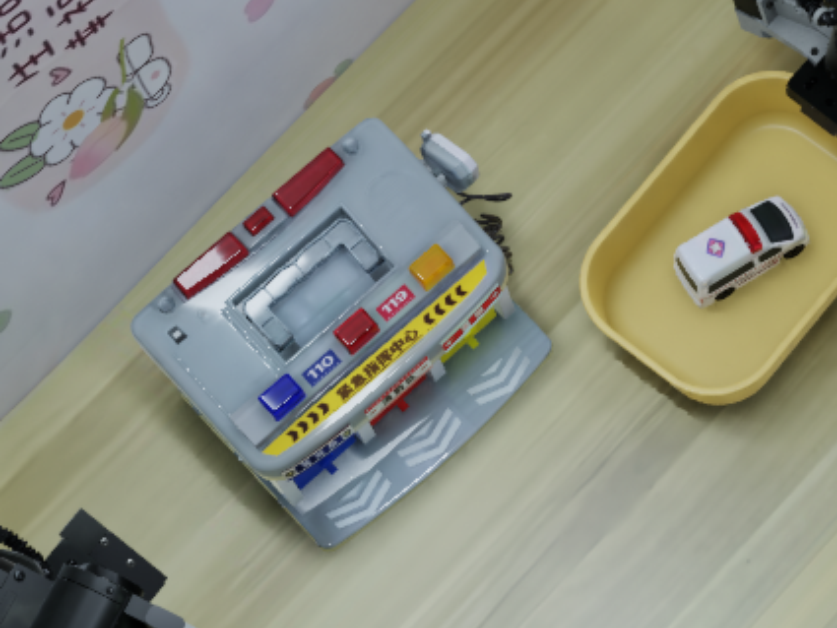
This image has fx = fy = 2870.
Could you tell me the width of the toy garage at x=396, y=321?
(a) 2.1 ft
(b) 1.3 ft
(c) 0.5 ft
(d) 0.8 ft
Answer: (d)
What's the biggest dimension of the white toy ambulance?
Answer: 0.3 ft.
